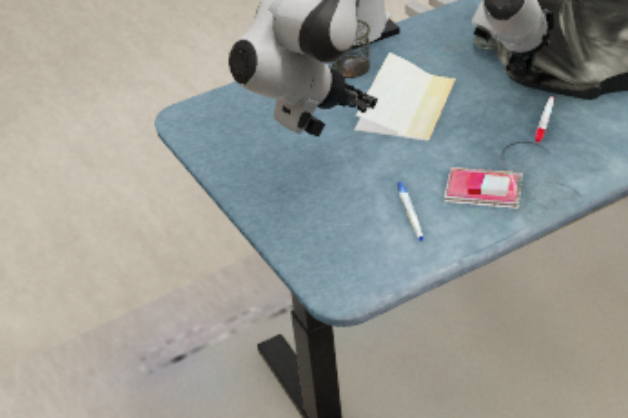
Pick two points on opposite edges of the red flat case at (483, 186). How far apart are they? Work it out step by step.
Real size ≈ 12.7 cm
Edges: (446, 183), (520, 190)
Size in the image = √((520 − 446)² + (190 − 183)²) = 74 px
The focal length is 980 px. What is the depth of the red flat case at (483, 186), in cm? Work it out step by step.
Depth = focal length × real size ÷ size in the image = 980 × 12.7 ÷ 74 = 168.2 cm
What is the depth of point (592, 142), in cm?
179.7
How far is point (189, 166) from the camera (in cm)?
188.6
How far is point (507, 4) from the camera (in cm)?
161.9
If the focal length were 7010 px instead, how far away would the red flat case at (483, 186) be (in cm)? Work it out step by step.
Depth = focal length × real size ÷ size in the image = 7010 × 12.7 ÷ 74 = 1203.1 cm
